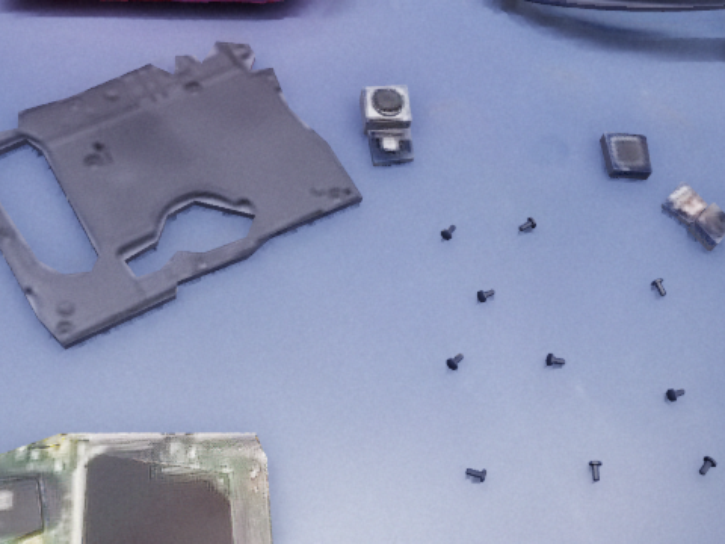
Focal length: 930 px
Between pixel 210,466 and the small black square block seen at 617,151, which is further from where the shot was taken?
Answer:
My answer is the small black square block seen at 617,151.
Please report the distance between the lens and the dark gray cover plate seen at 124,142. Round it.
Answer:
Somewhere near 17 centimeters.
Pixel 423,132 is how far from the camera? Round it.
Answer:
It's about 19 centimeters away.
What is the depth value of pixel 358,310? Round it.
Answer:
17 centimeters or so.
